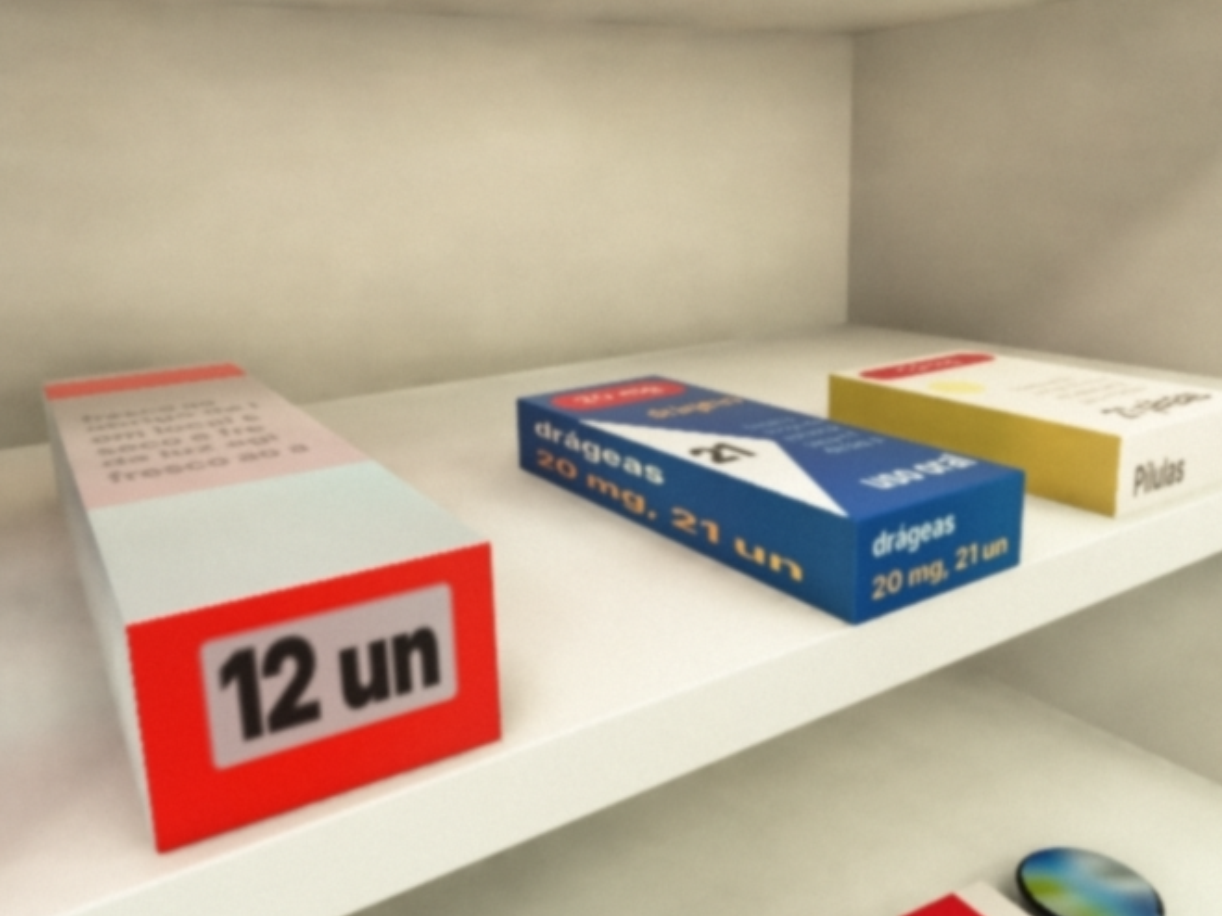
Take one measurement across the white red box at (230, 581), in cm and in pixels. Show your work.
True size ≈ 5.4 cm
Edge pixels: (92, 619), (459, 520)
Size in pixels = √((459 − 92)² + (619 − 520)²) = 380 px
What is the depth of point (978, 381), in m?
0.265
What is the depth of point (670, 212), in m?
0.417
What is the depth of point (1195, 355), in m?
0.346
